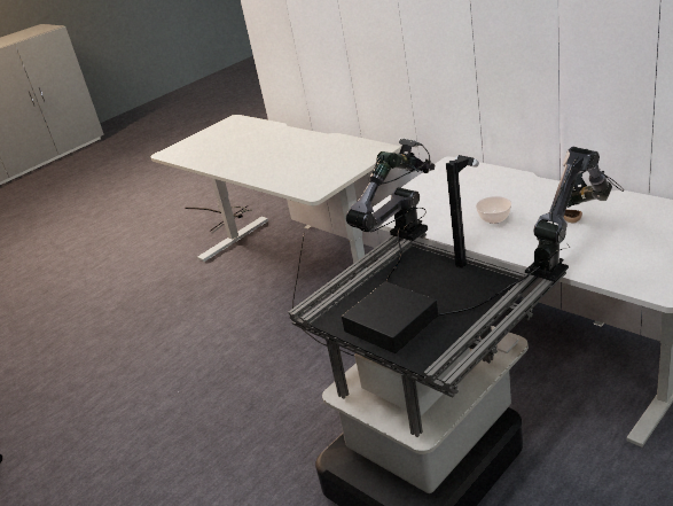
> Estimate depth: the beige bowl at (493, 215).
293 centimetres
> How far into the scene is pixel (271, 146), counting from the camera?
414 centimetres
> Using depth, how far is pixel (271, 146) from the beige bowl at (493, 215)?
165 centimetres
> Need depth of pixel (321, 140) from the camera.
409 centimetres
